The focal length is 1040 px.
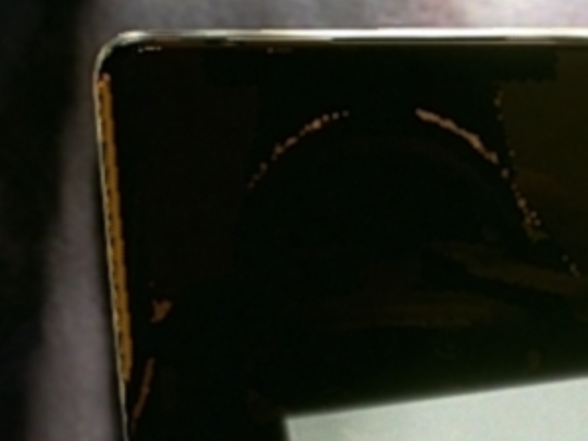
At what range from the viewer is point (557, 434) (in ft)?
0.465

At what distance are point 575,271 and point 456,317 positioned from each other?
0.017 metres

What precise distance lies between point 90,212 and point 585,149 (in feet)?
0.225

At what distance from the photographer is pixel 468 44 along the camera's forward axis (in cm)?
13.3

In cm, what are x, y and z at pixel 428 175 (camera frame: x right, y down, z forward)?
(1.8, -0.6, 13.7)

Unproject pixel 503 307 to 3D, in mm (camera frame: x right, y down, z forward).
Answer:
(28, 12, 139)

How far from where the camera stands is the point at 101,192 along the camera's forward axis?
0.149 metres

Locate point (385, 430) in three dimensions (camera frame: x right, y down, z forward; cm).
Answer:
(1.3, 2.9, 14.3)

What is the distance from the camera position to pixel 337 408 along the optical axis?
0.143 meters

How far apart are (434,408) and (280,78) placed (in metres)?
0.049

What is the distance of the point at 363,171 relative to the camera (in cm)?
13.7

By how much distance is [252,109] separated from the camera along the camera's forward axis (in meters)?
0.137

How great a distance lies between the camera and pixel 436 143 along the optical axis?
5.35 inches

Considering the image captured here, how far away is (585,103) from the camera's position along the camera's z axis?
13.3cm

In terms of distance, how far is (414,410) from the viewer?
14.3cm
